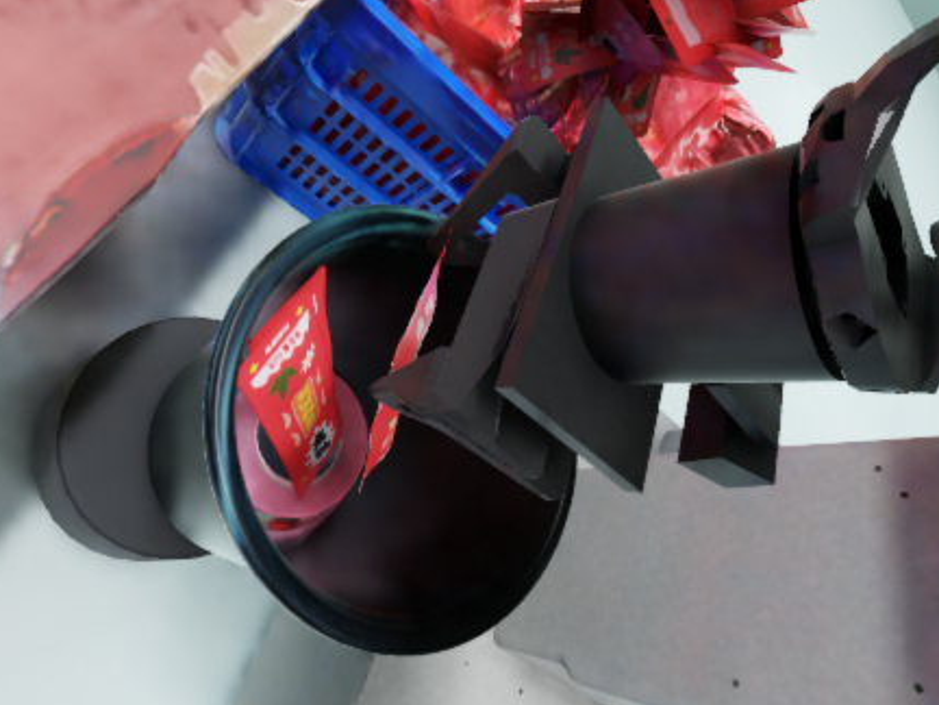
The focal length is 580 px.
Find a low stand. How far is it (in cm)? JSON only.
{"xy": [74, 466], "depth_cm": 45.2}
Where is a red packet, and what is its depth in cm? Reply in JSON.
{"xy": [420, 327], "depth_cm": 24.0}
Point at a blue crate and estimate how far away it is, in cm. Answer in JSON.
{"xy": [305, 85], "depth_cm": 61.9}
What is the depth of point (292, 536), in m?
0.54
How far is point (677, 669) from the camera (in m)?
0.37
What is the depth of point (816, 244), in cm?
11.1
